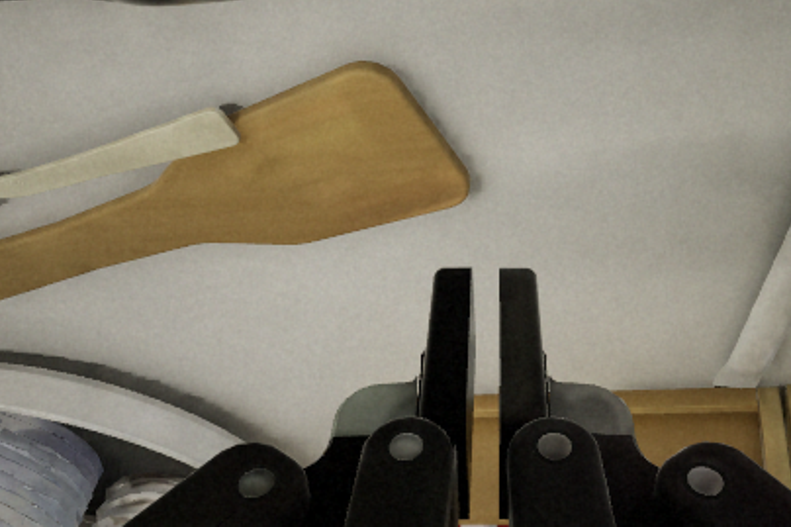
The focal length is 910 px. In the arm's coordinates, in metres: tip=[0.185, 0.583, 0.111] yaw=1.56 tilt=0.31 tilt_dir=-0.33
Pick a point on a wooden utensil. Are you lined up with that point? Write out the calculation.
Wooden utensil: at (290, 147)
Going straight down, the gripper lands at: (520, 13)
Error right in the image ≈ -0.063 m
Error up in the image ≈ -0.047 m
Image right, in the arm's axes = (cos(yaw), sin(yaw)) = (cos(1.56), sin(1.56)) = (0.011, 1.000)
Image up, in the arm's axes = (-sin(yaw), cos(yaw)) = (-1.000, 0.011)
Move = error right × image right + error up × image up = -0.063 × (0.011, 1.000) + (-0.047) × (-1.000, 0.011) = (0.046, -0.064) m
Target = tip + move = (0.185, 0.583) + (0.046, -0.064) = (0.231, 0.519) m
Length of the move = √(0.046² + (-0.064)²) = 0.079 m
Lined up (within 0.02 m)? 0.079 ≥ 0.02, so no
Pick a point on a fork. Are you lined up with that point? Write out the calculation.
Fork: at (206, 124)
Going straight down, the gripper lands at: (520, 13)
Error right in the image ≈ -0.085 m
Error up in the image ≈ -0.037 m
Image right, in the arm's axes = (cos(yaw), sin(yaw)) = (cos(1.56), sin(1.56)) = (0.011, 1.000)
Image up, in the arm's axes = (-sin(yaw), cos(yaw)) = (-1.000, 0.011)
Move = error right × image right + error up × image up = -0.085 × (0.011, 1.000) + (-0.037) × (-1.000, 0.011) = (0.036, -0.085) m
Target = tip + move = (0.185, 0.583) + (0.036, -0.085) = (0.221, 0.498) m
Length of the move = √(0.036² + (-0.085)²) = 0.092 m
Lined up (within 0.02 m)? 0.092 ≥ 0.02, so no
